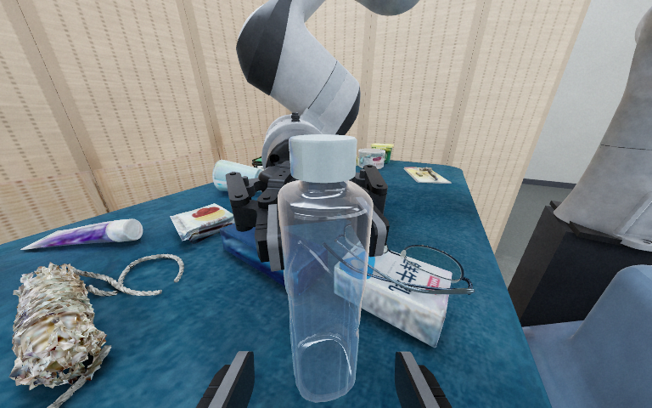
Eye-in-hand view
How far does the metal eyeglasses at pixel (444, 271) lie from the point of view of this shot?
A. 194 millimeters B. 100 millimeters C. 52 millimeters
A
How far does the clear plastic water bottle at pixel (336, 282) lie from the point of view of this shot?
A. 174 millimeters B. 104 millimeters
B
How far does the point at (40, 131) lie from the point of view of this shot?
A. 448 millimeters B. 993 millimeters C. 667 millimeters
C
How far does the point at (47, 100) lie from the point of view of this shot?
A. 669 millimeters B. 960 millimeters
A
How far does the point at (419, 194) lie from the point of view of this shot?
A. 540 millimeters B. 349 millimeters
A
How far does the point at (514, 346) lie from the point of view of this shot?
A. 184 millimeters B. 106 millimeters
A
